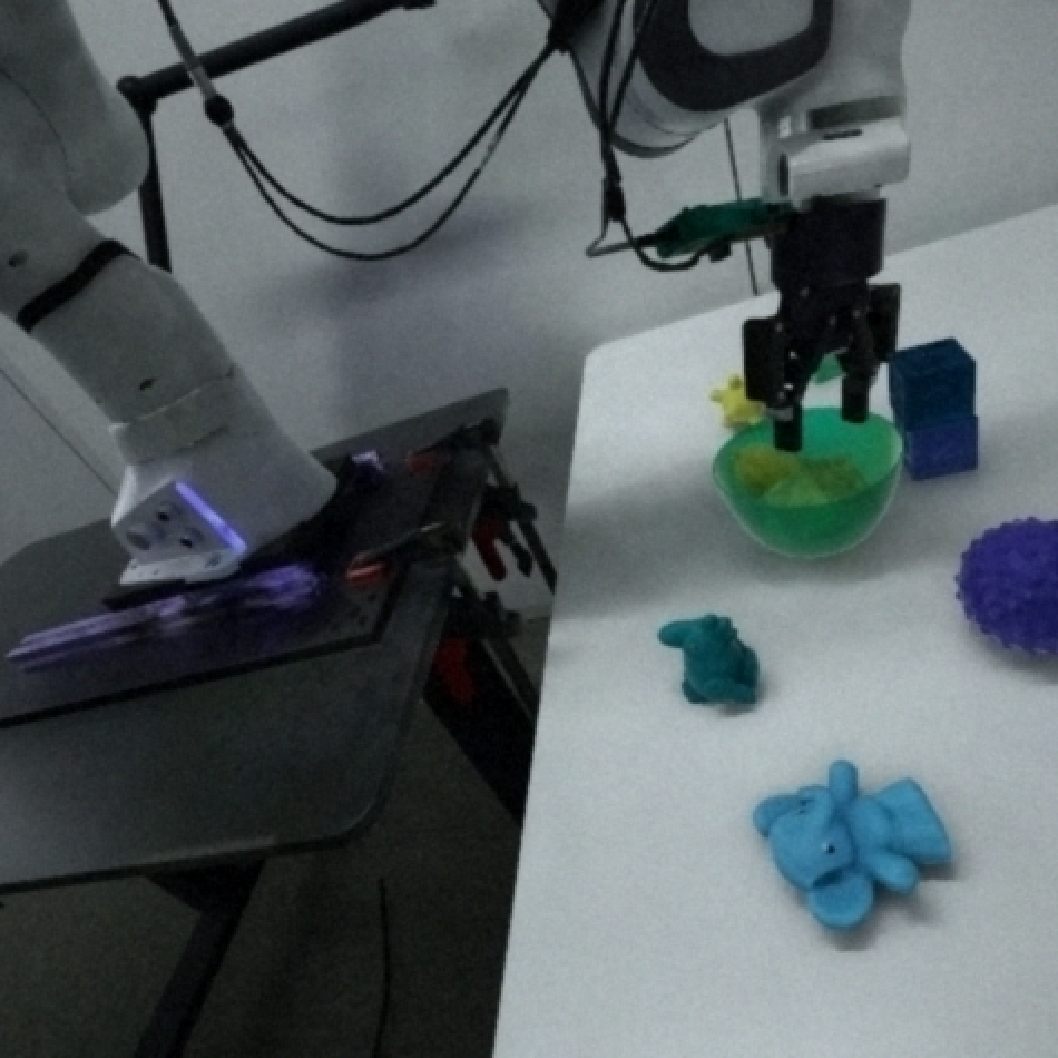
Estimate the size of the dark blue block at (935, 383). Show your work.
Physical span ≈ 7.5 cm
Opposite edges: (888, 393), (975, 375)
Apparent span = √((975 − 888)² + (393 − 375)²) = 89 px
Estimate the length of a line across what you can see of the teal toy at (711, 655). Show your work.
Physical span ≈ 6.4 cm
Opposite edges: (695, 619), (732, 701)
Apparent span = √((732 − 695)² + (701 − 619)²) = 90 px
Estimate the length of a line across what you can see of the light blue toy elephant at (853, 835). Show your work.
Physical span ≈ 8.8 cm
Opposite edges: (783, 877), (924, 793)
Apparent span = √((924 − 783)² + (877 − 793)²) = 164 px
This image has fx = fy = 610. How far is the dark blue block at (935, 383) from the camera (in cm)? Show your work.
Depth = focal length × physical span ÷ apparent span = 610 × 7.5 ÷ 89 = 51.4 cm
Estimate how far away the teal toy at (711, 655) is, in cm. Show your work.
Depth = focal length × physical span ÷ apparent span = 610 × 6.4 ÷ 90 = 43.4 cm
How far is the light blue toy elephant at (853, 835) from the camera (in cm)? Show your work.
Depth = focal length × physical span ÷ apparent span = 610 × 8.8 ÷ 164 = 32.7 cm
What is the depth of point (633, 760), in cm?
43.7
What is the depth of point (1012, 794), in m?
0.34
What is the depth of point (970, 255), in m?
0.91
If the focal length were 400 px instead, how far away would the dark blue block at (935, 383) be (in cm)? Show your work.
Depth = focal length × physical span ÷ apparent span = 400 × 7.5 ÷ 89 = 33.7 cm
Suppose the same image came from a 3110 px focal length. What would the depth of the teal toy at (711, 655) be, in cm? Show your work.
Depth = focal length × physical span ÷ apparent span = 3110 × 6.4 ÷ 90 = 221.2 cm
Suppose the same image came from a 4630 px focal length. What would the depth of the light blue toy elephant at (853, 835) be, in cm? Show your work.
Depth = focal length × physical span ÷ apparent span = 4630 × 8.8 ÷ 164 = 248.4 cm
